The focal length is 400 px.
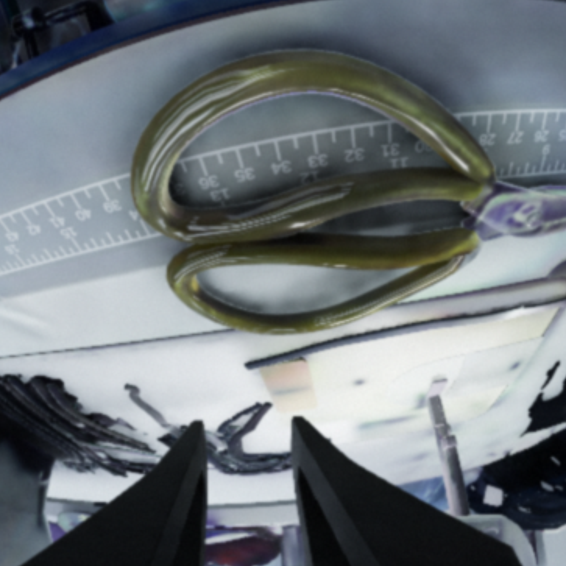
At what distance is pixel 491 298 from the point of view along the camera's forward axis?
0.523 feet

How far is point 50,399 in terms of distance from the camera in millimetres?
192

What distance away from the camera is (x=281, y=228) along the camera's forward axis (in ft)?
0.357

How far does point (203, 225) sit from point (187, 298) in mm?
32

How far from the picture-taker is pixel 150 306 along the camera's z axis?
14.6 centimetres

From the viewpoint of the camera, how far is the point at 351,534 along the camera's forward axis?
0.054m

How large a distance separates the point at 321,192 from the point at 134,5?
0.091 metres

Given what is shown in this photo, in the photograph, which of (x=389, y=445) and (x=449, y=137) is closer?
(x=449, y=137)

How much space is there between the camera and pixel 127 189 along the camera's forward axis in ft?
0.344

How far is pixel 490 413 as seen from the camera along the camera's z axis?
28.5 cm

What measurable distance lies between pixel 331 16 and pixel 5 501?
32.1 cm

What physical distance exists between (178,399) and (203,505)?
0.409 ft

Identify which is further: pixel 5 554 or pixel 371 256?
pixel 5 554

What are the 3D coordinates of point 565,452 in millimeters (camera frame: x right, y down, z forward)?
(355, 205, 381)

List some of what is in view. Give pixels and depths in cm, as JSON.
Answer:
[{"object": "yellow handled scissors", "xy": [437, 258], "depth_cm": 12.0}]

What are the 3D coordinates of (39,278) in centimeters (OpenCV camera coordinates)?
(-8.9, -0.2, 12.8)

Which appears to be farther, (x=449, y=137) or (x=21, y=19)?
(x=21, y=19)

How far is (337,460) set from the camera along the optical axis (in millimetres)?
77
